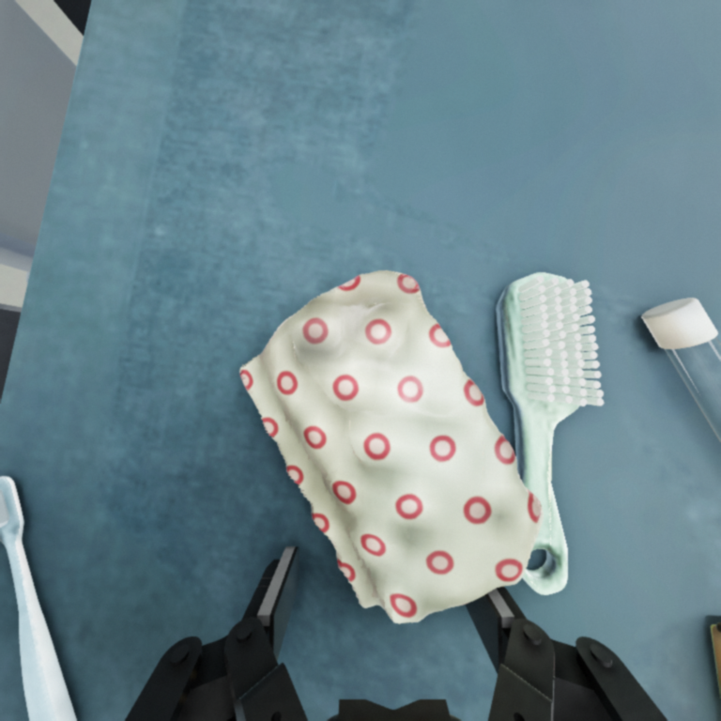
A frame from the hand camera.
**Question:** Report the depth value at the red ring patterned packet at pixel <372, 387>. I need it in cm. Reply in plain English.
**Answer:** In camera coordinates, the red ring patterned packet at pixel <372, 387> has a depth of 9.4 centimeters.

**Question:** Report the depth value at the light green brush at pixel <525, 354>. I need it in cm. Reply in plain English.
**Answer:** In camera coordinates, the light green brush at pixel <525, 354> has a depth of 12.0 centimeters.

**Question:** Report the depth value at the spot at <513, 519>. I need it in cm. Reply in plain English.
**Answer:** In camera coordinates, the spot at <513, 519> has a depth of 9.1 centimeters.

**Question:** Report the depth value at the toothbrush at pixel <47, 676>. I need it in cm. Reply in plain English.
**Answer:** In camera coordinates, the toothbrush at pixel <47, 676> has a depth of 11.8 centimeters.

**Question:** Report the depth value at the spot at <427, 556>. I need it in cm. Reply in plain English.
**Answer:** In camera coordinates, the spot at <427, 556> has a depth of 9.4 centimeters.

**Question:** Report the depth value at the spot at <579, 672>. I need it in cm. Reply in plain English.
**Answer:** In camera coordinates, the spot at <579, 672> has a depth of 7.5 centimeters.

